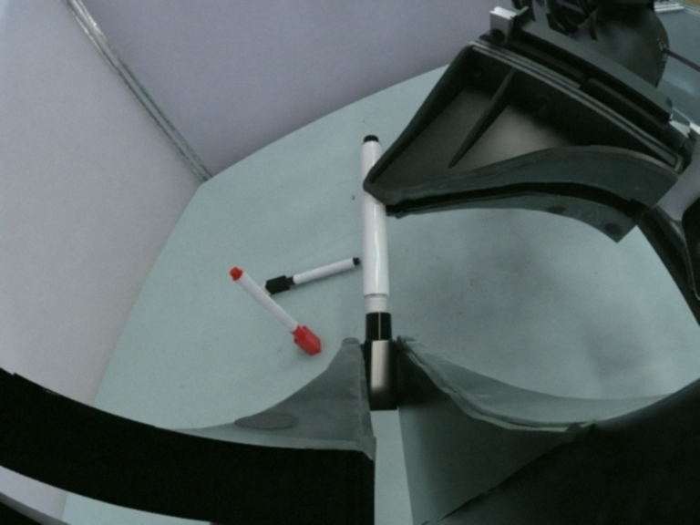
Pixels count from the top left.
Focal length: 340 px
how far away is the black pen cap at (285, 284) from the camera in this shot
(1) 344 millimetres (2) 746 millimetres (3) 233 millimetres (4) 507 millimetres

(1)

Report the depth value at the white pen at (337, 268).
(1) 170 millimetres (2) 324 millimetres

(2)

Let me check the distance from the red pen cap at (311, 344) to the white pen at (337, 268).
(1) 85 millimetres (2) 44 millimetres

(1)

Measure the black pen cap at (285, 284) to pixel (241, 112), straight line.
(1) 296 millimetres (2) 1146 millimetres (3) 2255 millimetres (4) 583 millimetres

(4)

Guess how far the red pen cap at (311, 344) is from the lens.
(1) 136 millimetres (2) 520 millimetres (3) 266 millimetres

(3)

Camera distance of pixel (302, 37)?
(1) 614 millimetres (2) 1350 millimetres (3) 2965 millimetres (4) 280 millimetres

(1)

